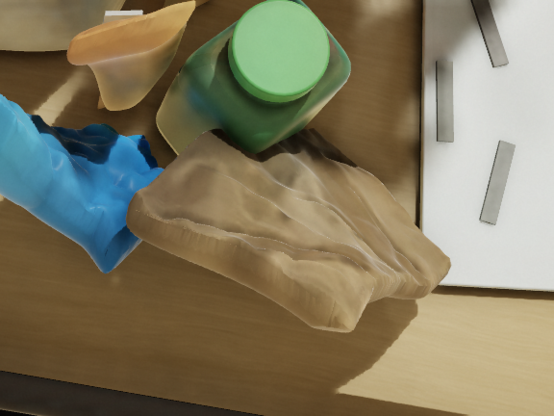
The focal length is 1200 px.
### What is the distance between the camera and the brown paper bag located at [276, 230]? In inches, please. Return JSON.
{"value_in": 27.9}

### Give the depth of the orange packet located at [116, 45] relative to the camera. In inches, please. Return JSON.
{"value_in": 26.7}

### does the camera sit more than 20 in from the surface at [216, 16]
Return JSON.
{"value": true}

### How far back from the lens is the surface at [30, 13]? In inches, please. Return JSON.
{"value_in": 30.8}

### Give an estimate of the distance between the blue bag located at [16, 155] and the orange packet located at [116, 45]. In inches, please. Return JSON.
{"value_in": 3.3}

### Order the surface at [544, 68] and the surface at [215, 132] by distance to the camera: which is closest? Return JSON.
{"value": "surface at [215, 132]"}

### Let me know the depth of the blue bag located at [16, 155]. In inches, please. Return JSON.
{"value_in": 26.6}

